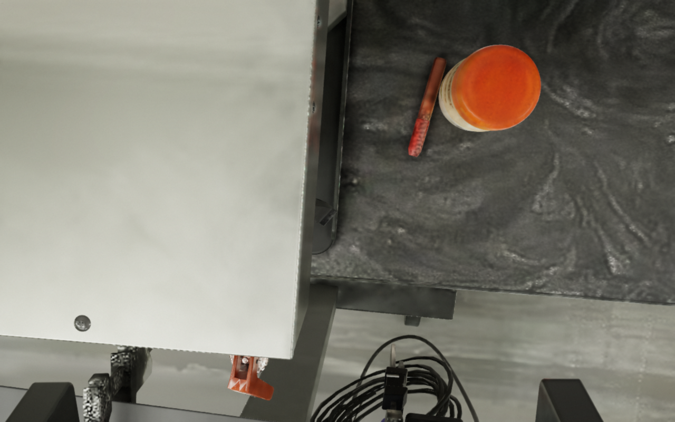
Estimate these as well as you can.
### Straight-line distance, pixel [68, 319] to the red marker at pixel [431, 84]? [cm] Leave out the unit.
50.9

### what depth is the red marker at pixel [431, 84] at
[cm] Leave out the unit.
76.7

### What's the distance to pixel [172, 378] from the camera position? [cm] Leave out the unit.
174.4

### which one is more distant pixel [450, 175] or pixel [157, 251]
pixel [450, 175]

### At what distance from the camera does pixel [305, 268] appear? [cm] Leave out the unit.
40.7

### what depth is pixel [43, 64] at
[cm] Leave out the unit.
34.7

